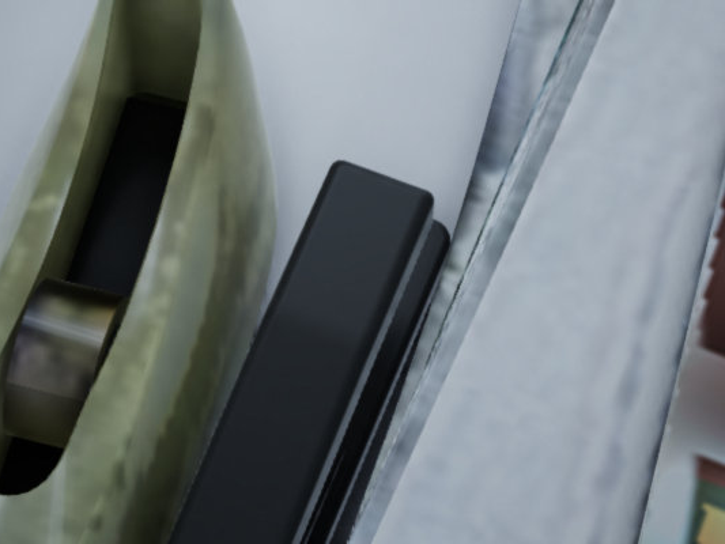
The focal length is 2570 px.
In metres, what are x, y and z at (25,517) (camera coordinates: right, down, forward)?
(-0.072, 0.053, 0.553)

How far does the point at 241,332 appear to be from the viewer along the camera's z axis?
63.7 centimetres

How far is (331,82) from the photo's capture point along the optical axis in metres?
0.682

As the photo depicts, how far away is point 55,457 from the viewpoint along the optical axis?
1.992 ft

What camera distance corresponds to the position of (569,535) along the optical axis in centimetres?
53.3

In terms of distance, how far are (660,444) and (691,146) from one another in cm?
7.2

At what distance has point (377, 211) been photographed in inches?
23.58

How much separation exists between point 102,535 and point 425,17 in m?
0.196

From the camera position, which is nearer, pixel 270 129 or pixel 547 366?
pixel 547 366

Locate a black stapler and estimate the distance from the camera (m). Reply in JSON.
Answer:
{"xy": [342, 339], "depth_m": 0.585}

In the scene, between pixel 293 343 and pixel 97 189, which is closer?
pixel 293 343

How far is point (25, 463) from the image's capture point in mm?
606

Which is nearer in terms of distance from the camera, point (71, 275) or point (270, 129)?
point (71, 275)

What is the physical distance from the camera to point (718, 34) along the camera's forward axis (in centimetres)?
58.5

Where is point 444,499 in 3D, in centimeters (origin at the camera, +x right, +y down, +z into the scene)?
(1.7, 4.7, 53.5)

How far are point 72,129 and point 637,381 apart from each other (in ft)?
0.512

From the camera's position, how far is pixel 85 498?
0.557 meters

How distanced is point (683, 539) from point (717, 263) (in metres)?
0.062
